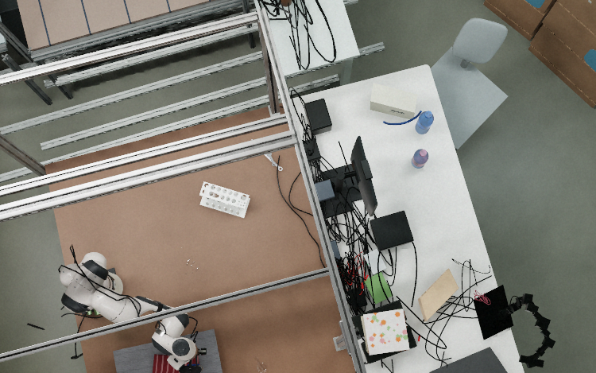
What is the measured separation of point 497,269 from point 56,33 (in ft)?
8.553

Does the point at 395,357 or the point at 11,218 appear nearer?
the point at 11,218

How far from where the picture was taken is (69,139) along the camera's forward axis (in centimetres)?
508.2

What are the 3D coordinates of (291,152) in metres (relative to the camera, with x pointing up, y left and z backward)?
(0.163, 0.032, -4.355)

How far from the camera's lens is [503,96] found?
4.582 meters

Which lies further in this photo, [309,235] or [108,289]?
[309,235]

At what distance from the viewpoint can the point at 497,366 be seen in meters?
4.144

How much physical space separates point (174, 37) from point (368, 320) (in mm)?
1612

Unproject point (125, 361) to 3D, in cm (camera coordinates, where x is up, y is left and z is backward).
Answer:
(-78.5, 77.6, -410.6)

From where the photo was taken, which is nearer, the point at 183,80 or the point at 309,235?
the point at 309,235

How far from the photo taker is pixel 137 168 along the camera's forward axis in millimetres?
4349

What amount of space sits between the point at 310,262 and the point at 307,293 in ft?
0.474

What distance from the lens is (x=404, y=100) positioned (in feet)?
13.924

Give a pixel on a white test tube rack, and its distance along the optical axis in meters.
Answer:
[234,204], 4.214 meters

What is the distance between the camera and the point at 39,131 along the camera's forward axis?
5.133 m

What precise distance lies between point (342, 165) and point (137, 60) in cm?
131.3

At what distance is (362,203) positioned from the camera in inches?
169.62

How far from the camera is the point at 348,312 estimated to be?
2.984m
